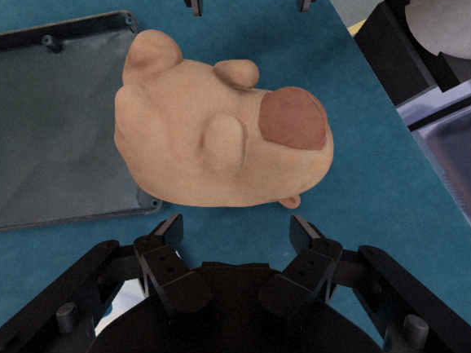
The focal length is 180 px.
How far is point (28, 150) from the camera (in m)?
0.265
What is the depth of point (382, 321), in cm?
7.3
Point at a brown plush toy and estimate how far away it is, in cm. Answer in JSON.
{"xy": [278, 138], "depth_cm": 13.6}
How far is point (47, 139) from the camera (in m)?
0.264
